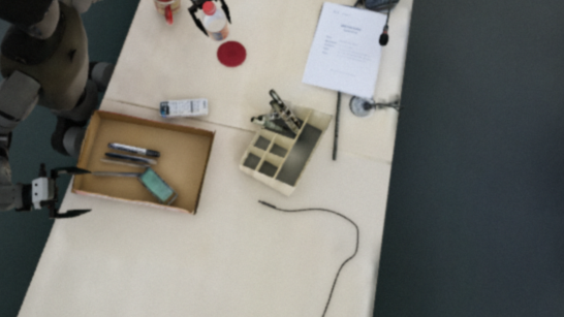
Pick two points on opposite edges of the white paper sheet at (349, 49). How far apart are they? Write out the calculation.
True span ≈ 21.1 cm
Opposite edges: (311, 40), (380, 57)
Span in pixels = √((380 - 311)² + (57 - 40)²) = 71 px
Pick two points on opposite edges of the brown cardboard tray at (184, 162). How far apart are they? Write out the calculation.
True span ≈ 33.9 cm
Opposite edges: (80, 150), (206, 173)
Span in pixels = √((206 - 80)² + (173 - 150)²) = 128 px
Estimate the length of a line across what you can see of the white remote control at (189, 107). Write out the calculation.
True span ≈ 13.3 cm
Opposite edges: (160, 109), (207, 106)
Span in pixels = √((207 - 160)² + (109 - 106)²) = 47 px
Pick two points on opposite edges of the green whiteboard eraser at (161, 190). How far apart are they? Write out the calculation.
True span ≈ 10.9 cm
Opposite edges: (143, 172), (172, 201)
Span in pixels = √((172 - 143)² + (201 - 172)²) = 41 px
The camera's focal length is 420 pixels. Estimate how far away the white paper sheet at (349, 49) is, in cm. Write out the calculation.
Distance from the camera = focal length × true span / span in pixels = 420 × 21.1 / 71 = 124.8 cm
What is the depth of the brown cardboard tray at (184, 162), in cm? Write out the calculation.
Distance from the camera = focal length × true span / span in pixels = 420 × 33.9 / 128 = 111.2 cm
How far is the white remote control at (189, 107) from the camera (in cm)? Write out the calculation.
Distance from the camera = focal length × true span / span in pixels = 420 × 13.3 / 47 = 118.9 cm
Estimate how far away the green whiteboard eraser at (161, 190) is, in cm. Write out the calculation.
Distance from the camera = focal length × true span / span in pixels = 420 × 10.9 / 41 = 111.7 cm
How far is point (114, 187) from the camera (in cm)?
113.8
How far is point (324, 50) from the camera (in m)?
1.28
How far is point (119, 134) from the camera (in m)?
1.19
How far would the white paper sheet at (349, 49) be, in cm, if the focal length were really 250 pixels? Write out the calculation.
Distance from the camera = focal length × true span / span in pixels = 250 × 21.1 / 71 = 74.3 cm
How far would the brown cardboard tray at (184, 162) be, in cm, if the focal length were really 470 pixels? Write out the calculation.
Distance from the camera = focal length × true span / span in pixels = 470 × 33.9 / 128 = 124.5 cm
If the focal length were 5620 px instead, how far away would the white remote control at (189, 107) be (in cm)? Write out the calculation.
Distance from the camera = focal length × true span / span in pixels = 5620 × 13.3 / 47 = 1590.3 cm
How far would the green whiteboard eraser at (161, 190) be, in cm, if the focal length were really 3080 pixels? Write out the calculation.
Distance from the camera = focal length × true span / span in pixels = 3080 × 10.9 / 41 = 818.8 cm
